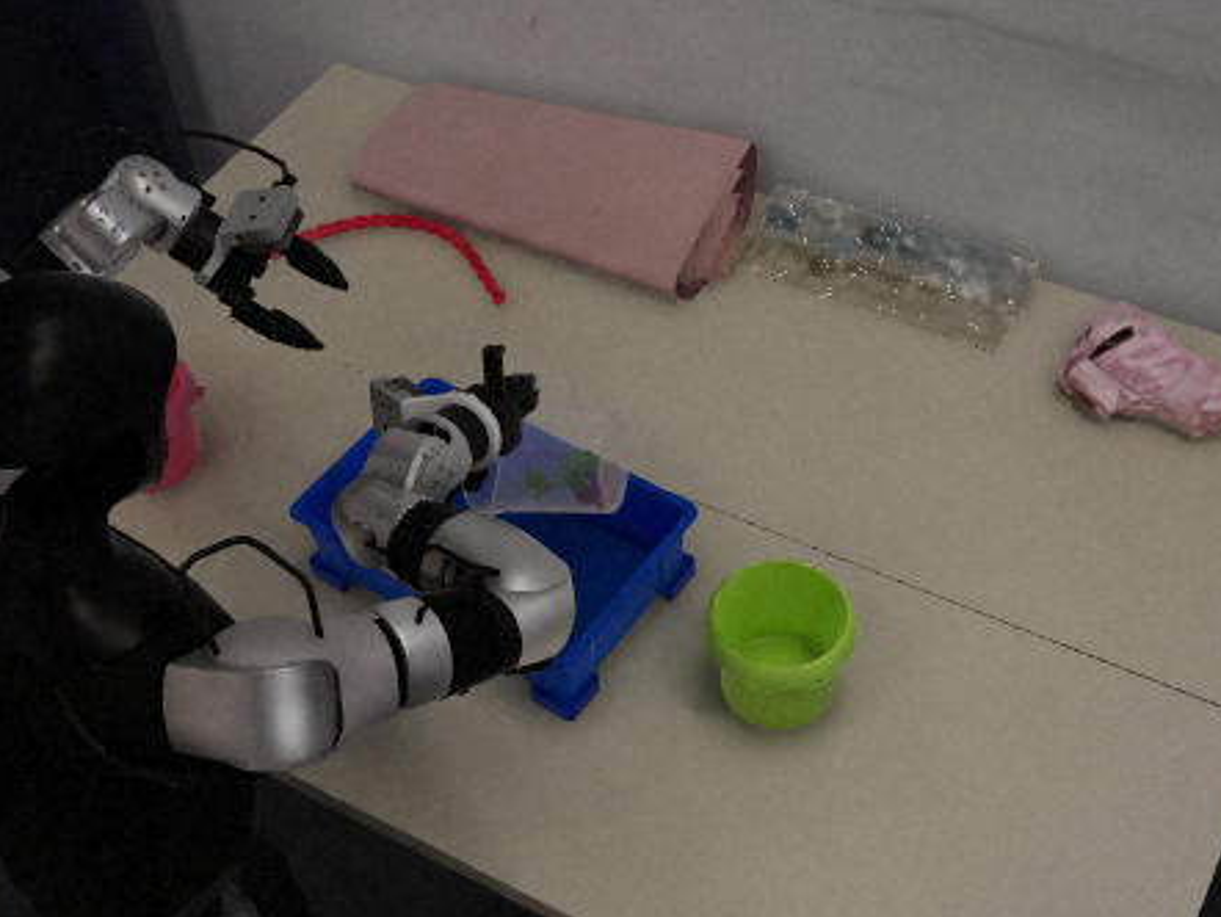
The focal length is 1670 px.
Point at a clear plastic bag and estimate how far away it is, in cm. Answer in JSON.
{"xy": [907, 255], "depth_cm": 165.2}
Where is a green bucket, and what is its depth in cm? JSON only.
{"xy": [799, 642], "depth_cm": 139.0}
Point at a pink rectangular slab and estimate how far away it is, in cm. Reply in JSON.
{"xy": [529, 164], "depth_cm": 175.3}
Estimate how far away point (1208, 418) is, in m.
1.481
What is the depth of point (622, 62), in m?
1.757
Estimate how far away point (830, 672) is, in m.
1.269
